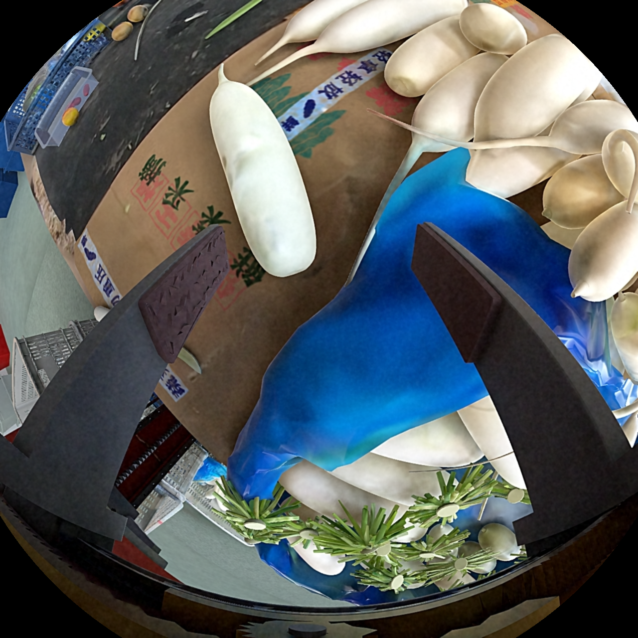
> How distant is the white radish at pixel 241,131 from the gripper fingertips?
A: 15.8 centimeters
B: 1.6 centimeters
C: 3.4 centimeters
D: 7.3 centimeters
A: 15.8 centimeters
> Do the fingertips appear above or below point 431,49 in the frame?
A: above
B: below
B: below
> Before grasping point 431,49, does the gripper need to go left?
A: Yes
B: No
B: No
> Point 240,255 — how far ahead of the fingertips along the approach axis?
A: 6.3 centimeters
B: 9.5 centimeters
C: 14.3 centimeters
C: 14.3 centimeters
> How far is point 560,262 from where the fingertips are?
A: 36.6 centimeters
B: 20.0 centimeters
B: 20.0 centimeters
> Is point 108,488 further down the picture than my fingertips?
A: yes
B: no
A: yes
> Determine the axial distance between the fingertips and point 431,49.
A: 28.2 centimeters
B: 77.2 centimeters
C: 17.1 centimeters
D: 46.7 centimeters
C: 17.1 centimeters
